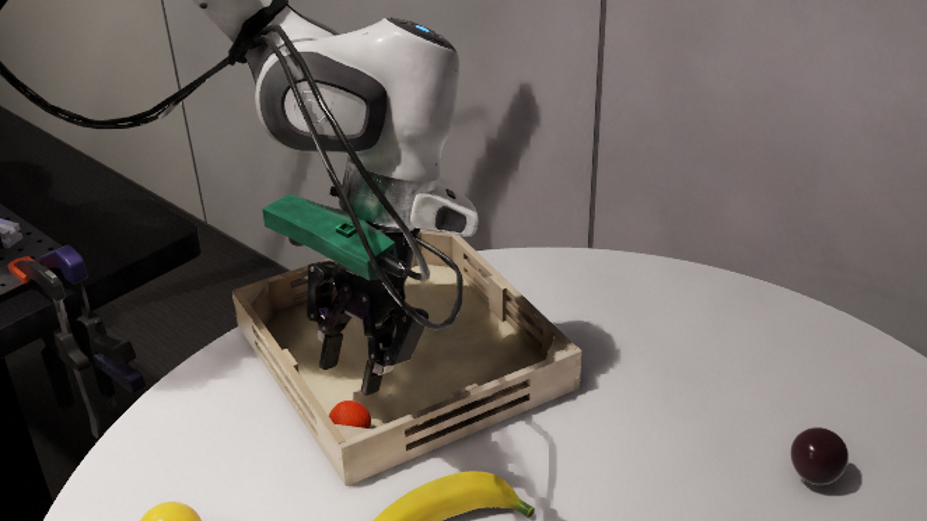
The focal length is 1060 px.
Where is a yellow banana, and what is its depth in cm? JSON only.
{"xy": [454, 493], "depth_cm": 99.5}
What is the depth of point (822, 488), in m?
1.040
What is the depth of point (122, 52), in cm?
267.0
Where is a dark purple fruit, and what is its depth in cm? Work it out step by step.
Position in the image: (821, 465)
Edge pixels: (798, 434), (840, 476)
Size in the image = sqrt((840 - 798)^2 + (476 - 434)^2) = 59 px
Actual size ≈ 5.4 cm
Distance from the camera = focal length * actual size / size in the image = 1060 * 5.4 / 59 = 97.0 cm
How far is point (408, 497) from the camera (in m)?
0.989
